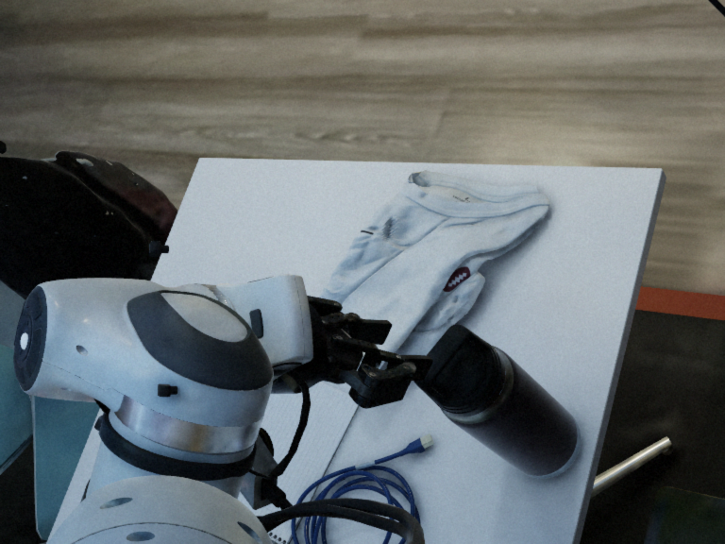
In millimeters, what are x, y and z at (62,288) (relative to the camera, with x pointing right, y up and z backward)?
(-195, -11, -668)

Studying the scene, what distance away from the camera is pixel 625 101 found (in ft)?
7.126

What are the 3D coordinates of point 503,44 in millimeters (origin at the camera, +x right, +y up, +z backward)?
(331, 532, -2411)

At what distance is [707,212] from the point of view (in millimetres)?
1969

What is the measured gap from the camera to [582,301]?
1207 millimetres

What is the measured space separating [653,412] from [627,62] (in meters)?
0.790

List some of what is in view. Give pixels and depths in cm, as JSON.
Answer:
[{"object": "blue coiled cable", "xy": [428, 439], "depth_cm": 121.5}, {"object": "dark bottle", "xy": [550, 439], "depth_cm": 106.6}]

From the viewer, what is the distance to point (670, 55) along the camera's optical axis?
7.102ft

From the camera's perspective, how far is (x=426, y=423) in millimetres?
1242

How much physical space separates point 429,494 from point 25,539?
1627 mm

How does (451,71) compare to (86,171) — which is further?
(451,71)

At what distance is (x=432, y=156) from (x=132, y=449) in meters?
1.819

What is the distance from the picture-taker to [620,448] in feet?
6.092

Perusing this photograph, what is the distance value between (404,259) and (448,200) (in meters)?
0.096

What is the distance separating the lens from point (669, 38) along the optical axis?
2.184 meters

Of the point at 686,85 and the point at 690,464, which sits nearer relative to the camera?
the point at 690,464

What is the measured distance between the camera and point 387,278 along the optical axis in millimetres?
1278

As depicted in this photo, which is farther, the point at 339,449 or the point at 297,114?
the point at 297,114
